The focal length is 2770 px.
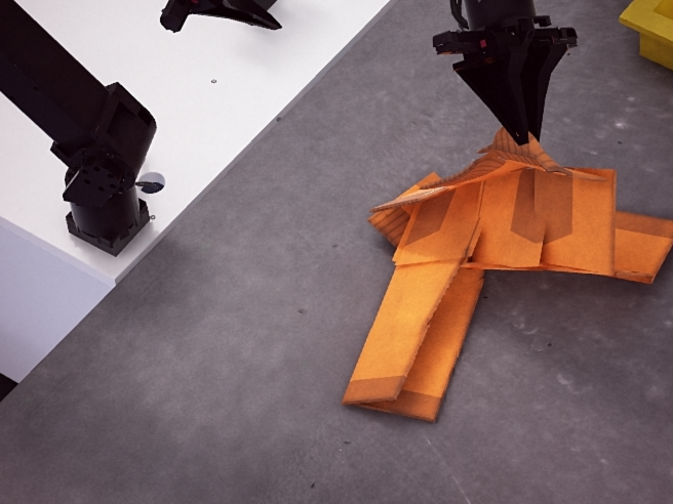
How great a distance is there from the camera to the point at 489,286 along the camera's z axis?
2.443 meters

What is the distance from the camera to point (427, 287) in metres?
2.406

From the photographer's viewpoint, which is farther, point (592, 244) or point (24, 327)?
point (24, 327)

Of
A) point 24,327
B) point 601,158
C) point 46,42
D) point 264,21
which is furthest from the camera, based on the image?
point 24,327

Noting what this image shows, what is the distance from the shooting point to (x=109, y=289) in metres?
2.832

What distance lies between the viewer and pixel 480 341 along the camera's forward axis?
2406 mm

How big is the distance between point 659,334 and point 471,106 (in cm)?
31.5

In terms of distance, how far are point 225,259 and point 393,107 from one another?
231 mm

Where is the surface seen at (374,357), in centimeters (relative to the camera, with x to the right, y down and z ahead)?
(3.3, 9.1, 238.8)

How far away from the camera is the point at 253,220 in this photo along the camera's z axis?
251.1 cm

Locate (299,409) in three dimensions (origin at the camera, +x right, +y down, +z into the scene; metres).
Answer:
(-0.032, 0.135, 2.375)

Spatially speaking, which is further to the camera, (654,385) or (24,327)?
(24,327)

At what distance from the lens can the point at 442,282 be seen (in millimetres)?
2397

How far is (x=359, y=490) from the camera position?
7.607 ft

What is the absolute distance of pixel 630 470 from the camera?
7.579 ft

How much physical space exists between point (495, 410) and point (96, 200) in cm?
39.5

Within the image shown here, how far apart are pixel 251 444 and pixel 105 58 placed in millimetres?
477
